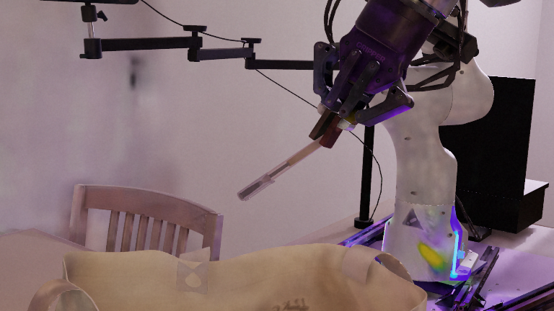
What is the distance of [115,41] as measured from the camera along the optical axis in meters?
1.260

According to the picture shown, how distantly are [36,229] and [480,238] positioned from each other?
108.7 cm

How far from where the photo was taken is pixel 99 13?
4.075ft

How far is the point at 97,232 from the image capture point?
6.632 feet

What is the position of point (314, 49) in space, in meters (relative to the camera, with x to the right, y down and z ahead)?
(0.042, -0.118, 0.786)

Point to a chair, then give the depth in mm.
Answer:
(151, 200), 1779 mm

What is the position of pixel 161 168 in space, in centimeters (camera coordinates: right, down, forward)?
(-35.3, 4.1, 218.4)

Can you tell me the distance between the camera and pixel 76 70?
1887mm

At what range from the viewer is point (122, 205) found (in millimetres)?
1821

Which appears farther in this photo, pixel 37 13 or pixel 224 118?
pixel 224 118

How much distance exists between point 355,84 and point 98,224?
142.4cm

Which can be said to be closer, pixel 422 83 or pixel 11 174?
pixel 422 83

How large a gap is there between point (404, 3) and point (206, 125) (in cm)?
163.9

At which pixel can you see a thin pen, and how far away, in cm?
(283, 168), 75.3 cm

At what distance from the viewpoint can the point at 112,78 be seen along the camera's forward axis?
1.985 metres

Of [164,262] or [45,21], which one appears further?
[45,21]

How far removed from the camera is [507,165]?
1672mm

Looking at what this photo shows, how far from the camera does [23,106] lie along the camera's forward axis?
1.776 meters

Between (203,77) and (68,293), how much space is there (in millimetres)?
1714
